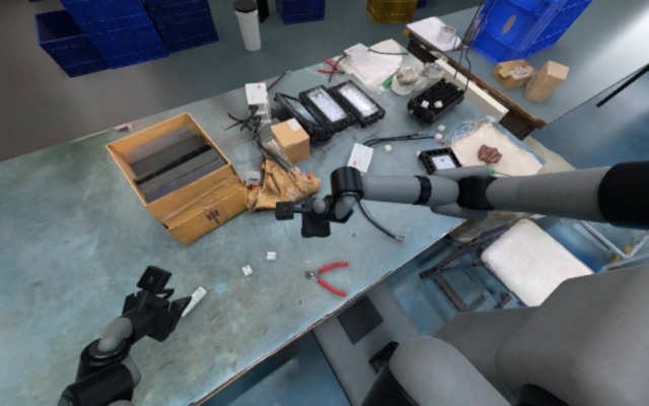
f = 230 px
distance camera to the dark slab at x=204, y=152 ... 0.601 m
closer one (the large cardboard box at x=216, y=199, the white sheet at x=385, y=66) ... the large cardboard box
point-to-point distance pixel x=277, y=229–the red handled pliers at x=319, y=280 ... 0.208 m
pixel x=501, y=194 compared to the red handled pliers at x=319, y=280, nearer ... pixel x=501, y=194
